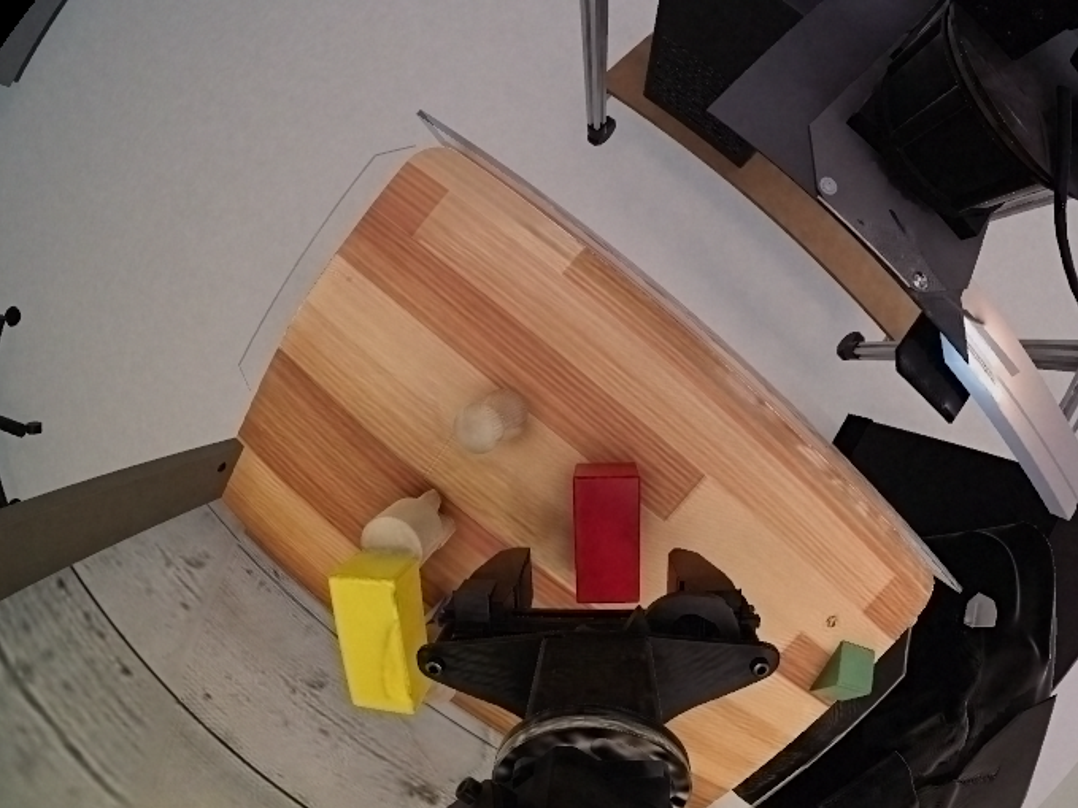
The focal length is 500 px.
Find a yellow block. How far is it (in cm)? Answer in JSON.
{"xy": [396, 627], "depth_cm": 16.7}
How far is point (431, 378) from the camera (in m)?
0.234
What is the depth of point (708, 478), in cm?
24.5
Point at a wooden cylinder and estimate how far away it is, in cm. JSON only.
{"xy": [415, 524], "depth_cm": 19.5}
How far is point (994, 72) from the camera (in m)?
0.102
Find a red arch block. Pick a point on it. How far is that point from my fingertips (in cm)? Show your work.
Where the fingertips would meet: at (599, 571), depth ≈ 19.0 cm
Red arch block: at (610, 537), depth ≈ 21.9 cm
Forward = object depth - fingertip depth = 21.9 - 19.0 = 2.9 cm
Right of the fingertips ≈ 0.4 cm
Down from the fingertips ≈ -0.9 cm
Straight-line distance = √(forward² + right² + down²) = √(2.9² + 0.4² + (-0.9)²) = 3.1 cm
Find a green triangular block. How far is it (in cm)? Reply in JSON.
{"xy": [851, 675], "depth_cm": 25.3}
